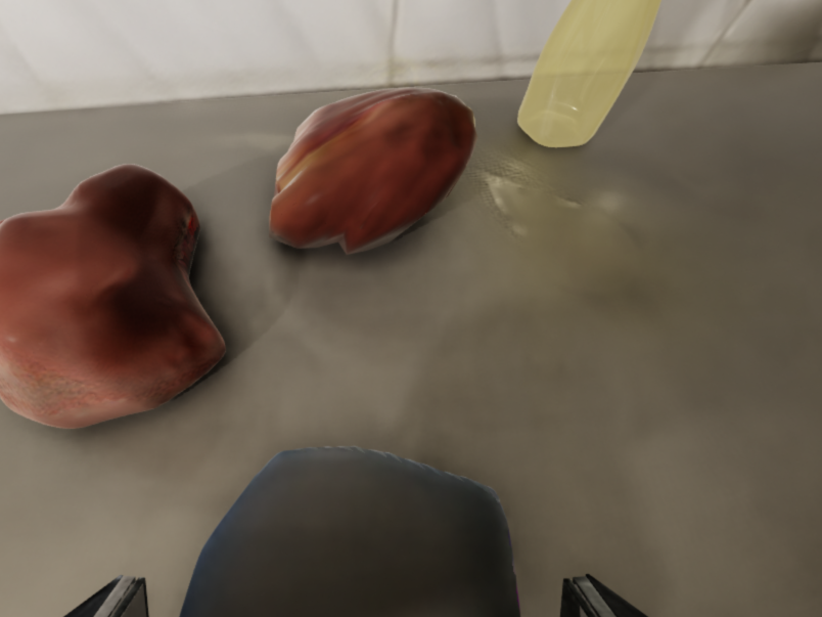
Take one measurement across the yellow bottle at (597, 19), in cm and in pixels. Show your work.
Physical size: about 4.3 cm
Edge pixels: (568, 4), (645, 45)
Size in pixels = sqrt((645 - 568)^2 + (45 - 4)^2) = 87 px
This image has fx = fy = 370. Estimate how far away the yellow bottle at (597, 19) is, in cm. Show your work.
Distance = focal length * physical size / size in pixels = 370 * 4.3 / 87 = 18.3 cm
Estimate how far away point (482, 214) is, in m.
0.206
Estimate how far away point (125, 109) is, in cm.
25.4
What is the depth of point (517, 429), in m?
0.150
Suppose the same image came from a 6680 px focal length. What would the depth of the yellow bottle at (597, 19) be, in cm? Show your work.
Distance = focal length * physical size / size in pixels = 6680 * 4.3 / 87 = 330.2 cm
